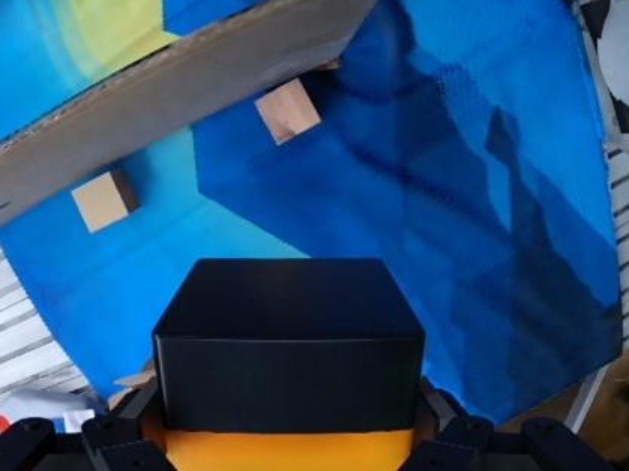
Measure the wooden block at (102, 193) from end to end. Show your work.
True span ≈ 4.8 cm
Endpoints: (95, 178), (116, 220)
Apparent span = sqrt((116 - 95)^2 + (220 - 178)^2) = 47 px
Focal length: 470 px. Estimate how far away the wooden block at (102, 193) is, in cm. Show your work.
Distance from the camera = focal length * true span / apparent span = 470 * 4.8 / 47 = 48.0 cm
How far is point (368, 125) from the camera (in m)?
0.502
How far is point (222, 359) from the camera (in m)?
0.124
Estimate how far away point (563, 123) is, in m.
0.504
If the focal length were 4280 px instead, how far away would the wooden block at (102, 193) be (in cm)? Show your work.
Distance from the camera = focal length * true span / apparent span = 4280 * 4.8 / 47 = 437.1 cm
